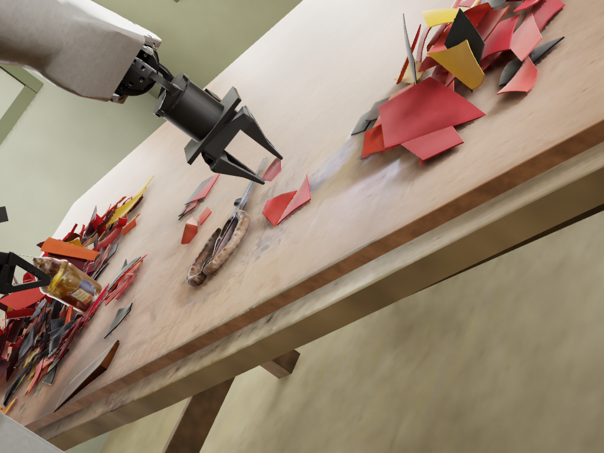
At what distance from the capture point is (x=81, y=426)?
5.254 ft

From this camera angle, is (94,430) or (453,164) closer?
(453,164)

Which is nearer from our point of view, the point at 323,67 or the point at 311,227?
the point at 311,227

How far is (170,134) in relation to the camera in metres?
2.416

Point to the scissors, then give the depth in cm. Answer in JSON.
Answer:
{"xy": [225, 241], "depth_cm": 146.7}

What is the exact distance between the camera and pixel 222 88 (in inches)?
88.28

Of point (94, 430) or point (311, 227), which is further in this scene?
point (94, 430)

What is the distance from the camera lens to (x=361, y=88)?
4.651ft

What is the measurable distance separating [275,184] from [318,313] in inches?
15.08

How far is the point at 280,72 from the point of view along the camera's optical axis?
1879 mm

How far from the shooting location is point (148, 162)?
2418 millimetres

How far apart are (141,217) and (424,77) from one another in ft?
3.202

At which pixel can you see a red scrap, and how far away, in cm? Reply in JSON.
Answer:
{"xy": [424, 104], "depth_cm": 111.6}

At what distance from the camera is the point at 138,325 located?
1600 mm

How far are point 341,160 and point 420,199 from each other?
28.7 cm

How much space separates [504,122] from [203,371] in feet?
1.713

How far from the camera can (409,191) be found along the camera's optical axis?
1.055m

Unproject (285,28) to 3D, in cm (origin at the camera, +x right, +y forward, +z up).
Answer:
(-3.2, 209.0, 37.4)

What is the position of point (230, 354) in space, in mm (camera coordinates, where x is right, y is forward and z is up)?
(-81, 1256, -146)
